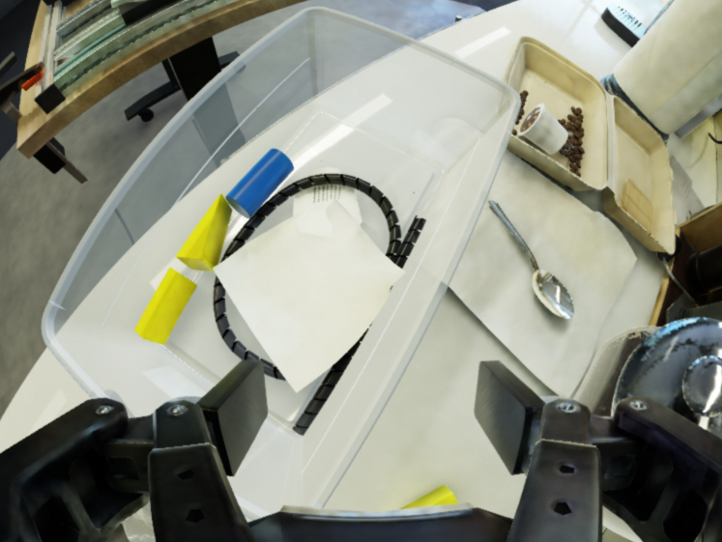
<question>Give me the direct distance from the blue block at pixel [278, 170] to the paper slip at pixel [311, 196]. (in cm) Format: JSON</question>
<answer>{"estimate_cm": 3.8}</answer>
<question>Say the depth of the spot at pixel [698, 375]. (in cm) Format: JSON</question>
<answer>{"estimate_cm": 11.4}</answer>
<question>If I'm looking through this camera, how far away is the white sheet at pixel [339, 285] in cm? Format: JSON</question>
<answer>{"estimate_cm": 26.3}</answer>
<question>i need the depth for the black cable wrap at pixel [386, 209]
(in cm) Format: JSON</question>
<answer>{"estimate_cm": 28.3}</answer>
<question>depth of the yellow block at pixel [205, 239]
(in cm) Format: JSON</question>
<answer>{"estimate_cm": 24.2}</answer>
